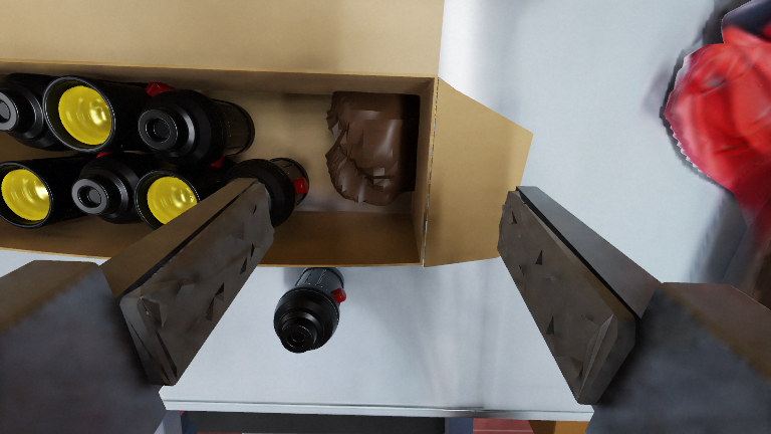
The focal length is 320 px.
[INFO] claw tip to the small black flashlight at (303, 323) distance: 127 millimeters
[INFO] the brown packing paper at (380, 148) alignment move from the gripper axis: 6 millimeters to the left, 13 millimeters down
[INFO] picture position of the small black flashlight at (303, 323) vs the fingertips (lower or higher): lower
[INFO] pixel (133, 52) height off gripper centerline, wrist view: 34 millimeters up
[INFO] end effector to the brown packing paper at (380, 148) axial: 113 millimeters
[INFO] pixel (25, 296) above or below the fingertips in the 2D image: below
